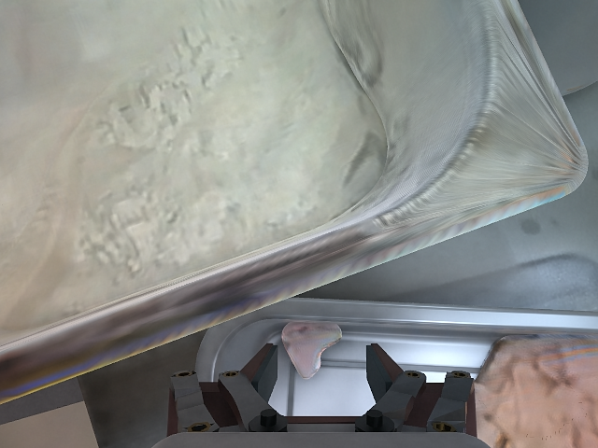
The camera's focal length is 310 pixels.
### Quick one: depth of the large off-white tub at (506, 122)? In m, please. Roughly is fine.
Roughly 0.09 meters.

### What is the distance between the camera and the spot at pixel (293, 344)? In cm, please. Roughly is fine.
Close to 21 centimeters.

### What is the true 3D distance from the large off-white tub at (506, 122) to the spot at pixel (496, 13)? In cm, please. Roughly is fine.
Approximately 3 centimeters.

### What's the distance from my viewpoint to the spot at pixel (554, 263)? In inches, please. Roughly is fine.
It's 9 inches away.

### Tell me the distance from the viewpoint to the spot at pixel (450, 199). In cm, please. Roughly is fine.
Roughly 9 centimeters from the viewpoint.

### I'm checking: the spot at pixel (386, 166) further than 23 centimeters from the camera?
No

